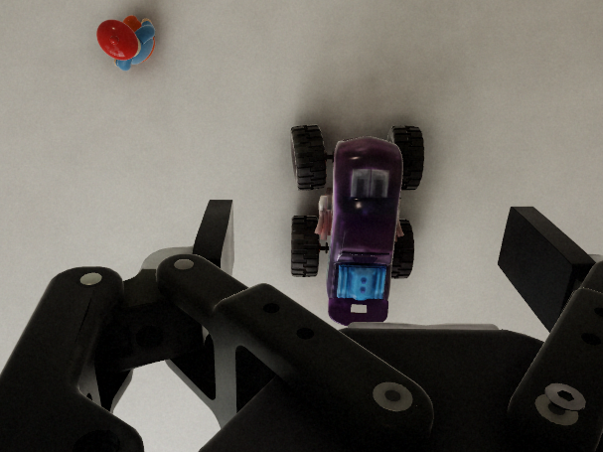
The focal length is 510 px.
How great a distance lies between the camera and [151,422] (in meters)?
0.264

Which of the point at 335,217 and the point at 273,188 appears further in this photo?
the point at 273,188

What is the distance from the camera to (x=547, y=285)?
0.444ft

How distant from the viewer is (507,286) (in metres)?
0.252

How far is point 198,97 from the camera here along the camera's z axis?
0.713 ft

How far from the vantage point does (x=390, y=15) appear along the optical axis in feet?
0.694

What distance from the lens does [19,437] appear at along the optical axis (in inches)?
2.72

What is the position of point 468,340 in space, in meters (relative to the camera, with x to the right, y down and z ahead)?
(0.031, 0.021, 0.095)

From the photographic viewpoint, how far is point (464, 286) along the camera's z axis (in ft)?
0.823

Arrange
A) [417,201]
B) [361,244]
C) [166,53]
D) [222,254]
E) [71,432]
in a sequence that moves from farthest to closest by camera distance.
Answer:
[417,201] → [166,53] → [361,244] → [222,254] → [71,432]

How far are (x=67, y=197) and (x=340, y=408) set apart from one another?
19.4cm

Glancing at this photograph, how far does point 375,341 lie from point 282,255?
14.9 centimetres

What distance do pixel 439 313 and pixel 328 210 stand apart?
0.297 feet

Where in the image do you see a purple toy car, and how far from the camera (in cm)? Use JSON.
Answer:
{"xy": [378, 229], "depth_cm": 18.8}

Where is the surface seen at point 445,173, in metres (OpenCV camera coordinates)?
(0.066, -0.024, 0.233)

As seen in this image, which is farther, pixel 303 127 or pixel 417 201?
pixel 417 201

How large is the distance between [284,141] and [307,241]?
0.154 ft

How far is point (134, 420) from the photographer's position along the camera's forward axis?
263mm
